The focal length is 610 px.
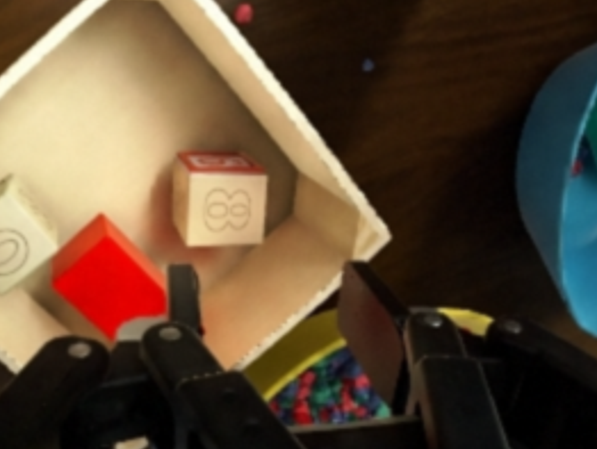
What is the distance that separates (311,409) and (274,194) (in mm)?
98

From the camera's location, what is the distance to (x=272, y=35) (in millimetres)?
245

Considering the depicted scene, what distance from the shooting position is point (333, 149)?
0.273m

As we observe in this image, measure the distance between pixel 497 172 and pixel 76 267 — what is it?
0.222 meters

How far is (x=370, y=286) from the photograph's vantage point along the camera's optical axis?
0.157 metres

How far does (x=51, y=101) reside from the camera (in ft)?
0.702

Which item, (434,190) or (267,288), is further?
(434,190)

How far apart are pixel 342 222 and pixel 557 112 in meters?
0.125

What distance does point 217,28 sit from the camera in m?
0.174

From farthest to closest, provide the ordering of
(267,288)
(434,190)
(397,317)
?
(434,190) → (267,288) → (397,317)

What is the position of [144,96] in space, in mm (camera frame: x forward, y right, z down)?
(228, -60, -50)

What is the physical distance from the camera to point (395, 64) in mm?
272

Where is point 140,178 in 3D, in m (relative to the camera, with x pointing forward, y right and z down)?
(0.238, -0.064, -0.018)

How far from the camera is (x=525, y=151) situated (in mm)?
299

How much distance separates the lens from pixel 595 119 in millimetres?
305

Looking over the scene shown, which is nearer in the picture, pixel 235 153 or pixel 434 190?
pixel 235 153

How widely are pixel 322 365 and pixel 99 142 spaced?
132mm
